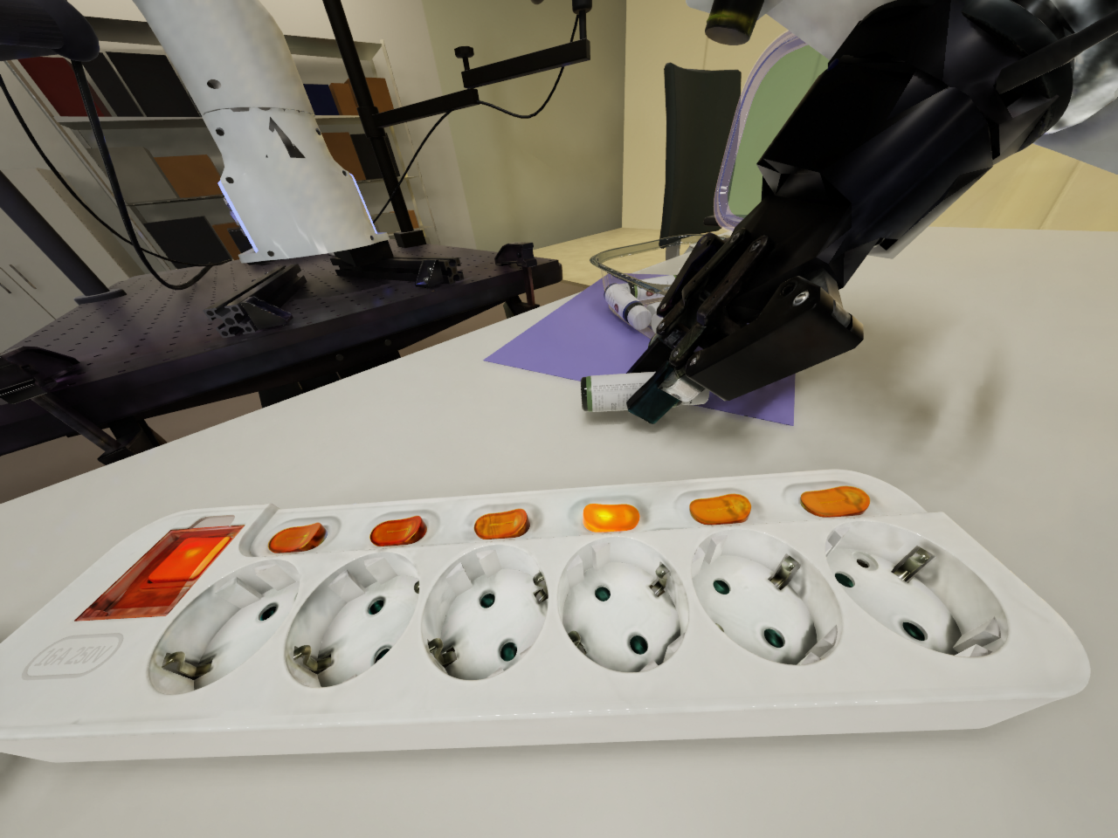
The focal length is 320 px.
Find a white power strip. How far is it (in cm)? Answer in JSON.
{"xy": [266, 631], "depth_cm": 11.6}
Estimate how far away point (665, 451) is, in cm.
19.9
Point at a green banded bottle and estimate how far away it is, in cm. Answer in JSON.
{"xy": [616, 388], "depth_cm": 20.2}
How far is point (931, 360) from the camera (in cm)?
25.2
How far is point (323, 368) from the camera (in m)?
0.43
